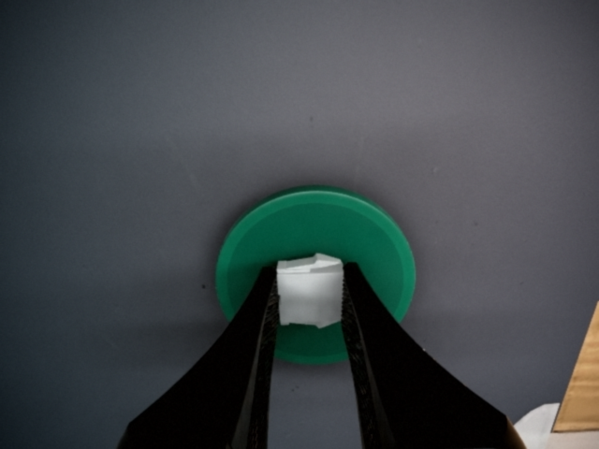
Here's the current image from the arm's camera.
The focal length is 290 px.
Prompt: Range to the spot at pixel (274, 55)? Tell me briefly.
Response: Estimated at 104 millimeters.

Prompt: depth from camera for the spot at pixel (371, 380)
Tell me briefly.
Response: About 71 millimeters from the camera.

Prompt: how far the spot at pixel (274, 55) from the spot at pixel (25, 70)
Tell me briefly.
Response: Straight line: 91 millimeters.

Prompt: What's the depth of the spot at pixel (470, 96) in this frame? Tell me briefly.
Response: Depth: 108 millimeters.

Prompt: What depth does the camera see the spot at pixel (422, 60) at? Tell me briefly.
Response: Around 104 millimeters.

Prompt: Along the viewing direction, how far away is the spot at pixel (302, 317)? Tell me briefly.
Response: Close to 116 millimeters.

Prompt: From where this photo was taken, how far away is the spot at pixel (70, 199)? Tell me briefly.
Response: 123 millimeters or so.

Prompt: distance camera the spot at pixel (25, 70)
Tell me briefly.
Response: Roughly 106 millimeters from the viewpoint.

